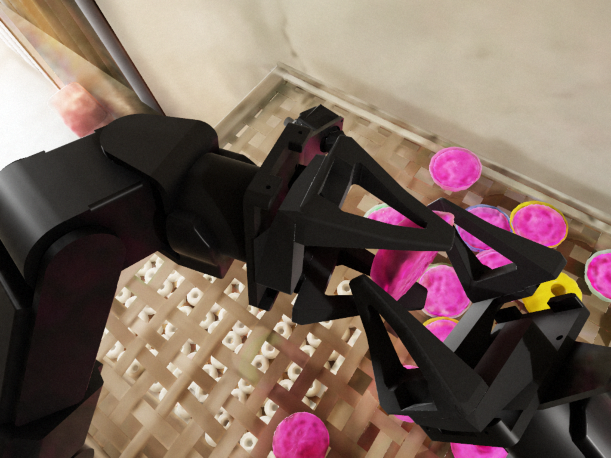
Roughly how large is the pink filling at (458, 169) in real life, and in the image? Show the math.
Real size ≈ 5.7 cm
Opposite edges: (433, 164), (478, 173)
Size in pixels = √((478 - 433)² + (173 - 164)²) = 46 px
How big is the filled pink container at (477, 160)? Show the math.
Real size ≈ 6.7 cm
Opposite edges: (433, 179), (477, 157)
Size in pixels = √((477 - 433)² + (179 - 157)²) = 49 px
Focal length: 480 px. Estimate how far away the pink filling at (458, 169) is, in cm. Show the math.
Distance = focal length × real size / size in pixels = 480 × 5.7 / 46 = 59.5 cm
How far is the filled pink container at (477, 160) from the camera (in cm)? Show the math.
Distance = focal length × real size / size in pixels = 480 × 6.7 / 49 = 65.6 cm
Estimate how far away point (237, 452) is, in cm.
52.3
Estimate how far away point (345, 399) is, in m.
0.531
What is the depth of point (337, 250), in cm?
31.0
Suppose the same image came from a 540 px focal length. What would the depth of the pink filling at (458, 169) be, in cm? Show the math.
Distance = focal length × real size / size in pixels = 540 × 5.7 / 46 = 66.9 cm
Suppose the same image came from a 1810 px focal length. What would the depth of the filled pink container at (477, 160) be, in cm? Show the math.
Distance = focal length × real size / size in pixels = 1810 × 6.7 / 49 = 247.5 cm
